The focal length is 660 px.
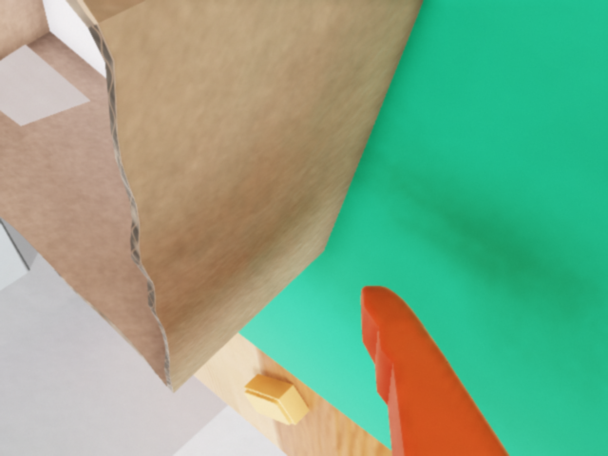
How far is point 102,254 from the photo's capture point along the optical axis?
0.565 ft

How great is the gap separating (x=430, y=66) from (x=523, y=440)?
0.102 metres

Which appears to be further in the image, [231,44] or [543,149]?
[543,149]

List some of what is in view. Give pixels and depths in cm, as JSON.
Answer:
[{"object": "yellow toy brick", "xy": [282, 406], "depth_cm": 28.9}]

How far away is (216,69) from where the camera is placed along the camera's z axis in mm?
72

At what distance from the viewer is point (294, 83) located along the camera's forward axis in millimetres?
90

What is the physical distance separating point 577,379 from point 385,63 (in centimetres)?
7.7

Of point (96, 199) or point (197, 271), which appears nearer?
point (197, 271)

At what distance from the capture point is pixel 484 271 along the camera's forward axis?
13.7 cm

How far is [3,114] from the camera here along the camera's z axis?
7.65 inches

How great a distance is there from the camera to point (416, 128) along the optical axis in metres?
0.126

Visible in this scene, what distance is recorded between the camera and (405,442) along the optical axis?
95 mm

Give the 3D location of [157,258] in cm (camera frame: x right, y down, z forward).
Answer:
(-2.1, 0.4, 9.5)

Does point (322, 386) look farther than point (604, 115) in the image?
Yes

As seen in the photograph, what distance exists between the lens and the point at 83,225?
6.94 inches

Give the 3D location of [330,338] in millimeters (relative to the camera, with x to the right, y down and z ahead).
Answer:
(8, 36, 212)

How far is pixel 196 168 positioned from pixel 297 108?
21mm

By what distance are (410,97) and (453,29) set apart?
1.8cm
